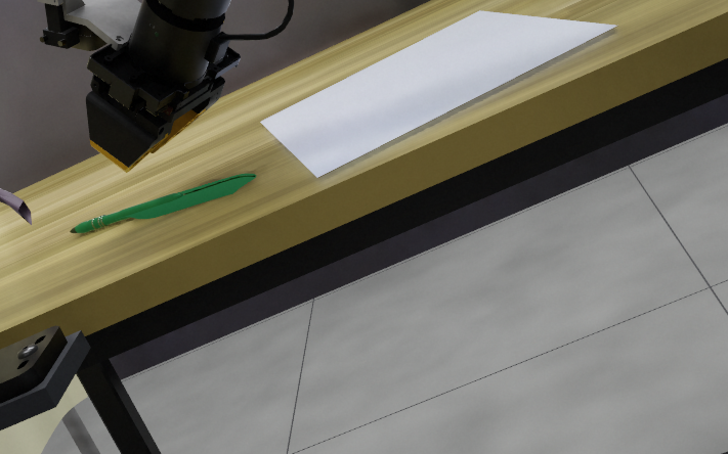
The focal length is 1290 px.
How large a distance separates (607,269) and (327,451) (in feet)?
2.133

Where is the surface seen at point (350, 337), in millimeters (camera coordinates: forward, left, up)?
(2756, 28, -237)

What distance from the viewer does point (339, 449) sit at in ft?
7.437

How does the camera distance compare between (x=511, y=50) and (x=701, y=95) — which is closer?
(x=701, y=95)

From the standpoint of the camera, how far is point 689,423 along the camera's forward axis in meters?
1.842

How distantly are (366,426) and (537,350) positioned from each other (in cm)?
33.2

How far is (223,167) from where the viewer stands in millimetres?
1000

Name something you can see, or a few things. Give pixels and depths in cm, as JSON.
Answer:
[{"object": "green feather quill pen", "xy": [161, 205], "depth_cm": 95.1}, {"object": "white paper sheet", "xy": [457, 61], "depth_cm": 95.5}]

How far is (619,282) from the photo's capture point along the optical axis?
2.404 meters

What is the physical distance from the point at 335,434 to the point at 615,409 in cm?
57.3

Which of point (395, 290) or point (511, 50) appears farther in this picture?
point (395, 290)

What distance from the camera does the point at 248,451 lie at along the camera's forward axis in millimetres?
2434

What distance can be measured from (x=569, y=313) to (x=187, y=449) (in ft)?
2.654

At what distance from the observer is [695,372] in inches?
77.57

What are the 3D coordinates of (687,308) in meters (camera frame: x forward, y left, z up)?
(2.184, -0.539, -0.136)

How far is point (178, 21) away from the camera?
86.4cm

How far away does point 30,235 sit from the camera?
110.9 centimetres

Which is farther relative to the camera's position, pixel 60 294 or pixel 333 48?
pixel 333 48
